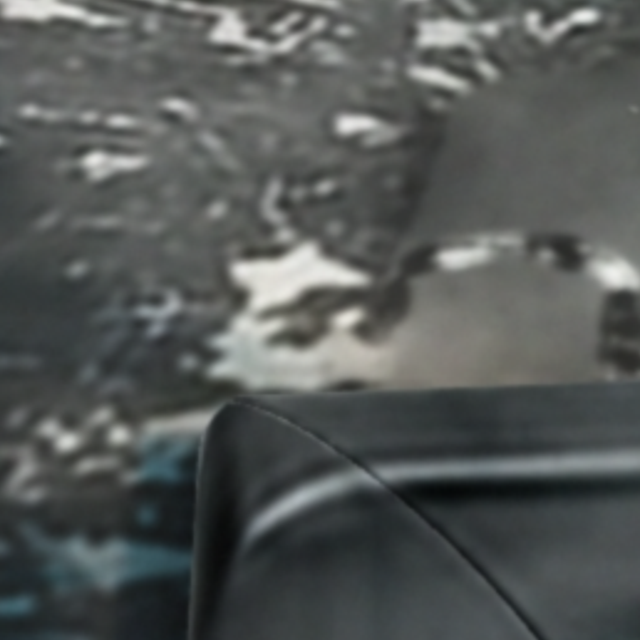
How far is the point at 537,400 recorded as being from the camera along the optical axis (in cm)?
11.5

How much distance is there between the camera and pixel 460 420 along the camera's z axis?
0.372 feet

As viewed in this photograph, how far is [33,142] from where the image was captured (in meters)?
0.168

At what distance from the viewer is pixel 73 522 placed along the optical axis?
14.2 cm

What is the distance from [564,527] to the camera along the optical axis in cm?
10.7

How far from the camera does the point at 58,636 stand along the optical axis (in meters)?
0.136

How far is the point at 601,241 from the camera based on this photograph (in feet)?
0.515

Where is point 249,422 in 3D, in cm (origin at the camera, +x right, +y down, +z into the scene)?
(-0.5, 0.7, 11.7)

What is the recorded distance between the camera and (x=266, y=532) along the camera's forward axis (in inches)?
4.36

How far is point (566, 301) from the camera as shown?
0.503 feet
